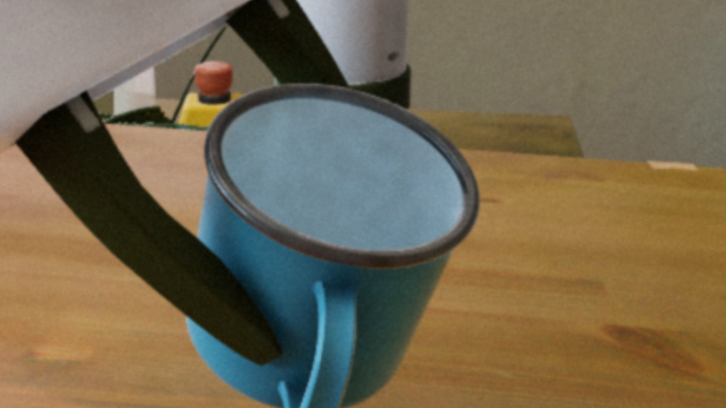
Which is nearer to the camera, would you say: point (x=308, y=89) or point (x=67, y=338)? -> point (x=308, y=89)
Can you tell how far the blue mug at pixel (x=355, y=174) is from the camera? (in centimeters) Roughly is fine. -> It's 41 cm away.
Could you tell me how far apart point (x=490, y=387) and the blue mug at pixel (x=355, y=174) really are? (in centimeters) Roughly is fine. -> My estimate is 12 cm.
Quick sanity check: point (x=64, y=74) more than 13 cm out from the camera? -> yes
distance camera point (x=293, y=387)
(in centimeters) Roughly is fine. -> The depth is 36 cm.
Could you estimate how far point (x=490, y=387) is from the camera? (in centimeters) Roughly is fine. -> Point (x=490, y=387) sits about 47 cm away.
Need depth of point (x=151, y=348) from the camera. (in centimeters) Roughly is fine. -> It's 48 cm away.
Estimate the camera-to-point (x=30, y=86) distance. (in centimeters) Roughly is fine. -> It's about 31 cm away.
